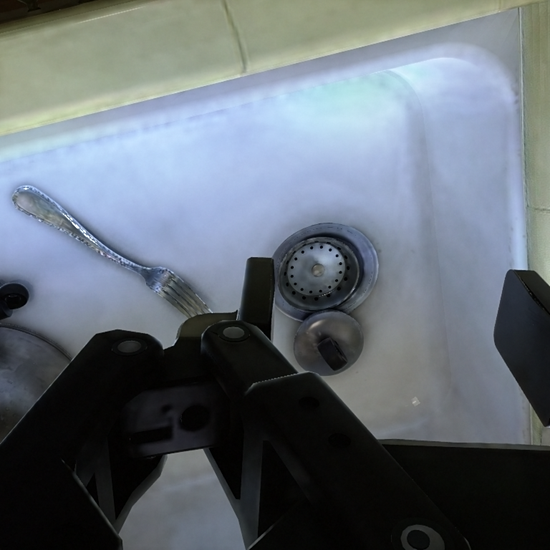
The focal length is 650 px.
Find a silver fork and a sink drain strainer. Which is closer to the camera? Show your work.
Silver fork: at (33, 208), depth ≈ 58.3 cm
Sink drain strainer: at (319, 266), depth ≈ 66.1 cm
Compare the depths: 58.3 < 66.1
Closer to the camera: silver fork
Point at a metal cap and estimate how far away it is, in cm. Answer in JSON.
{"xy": [343, 344], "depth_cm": 67.0}
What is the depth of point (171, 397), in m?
0.11
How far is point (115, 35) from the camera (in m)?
0.35
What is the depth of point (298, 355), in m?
0.67
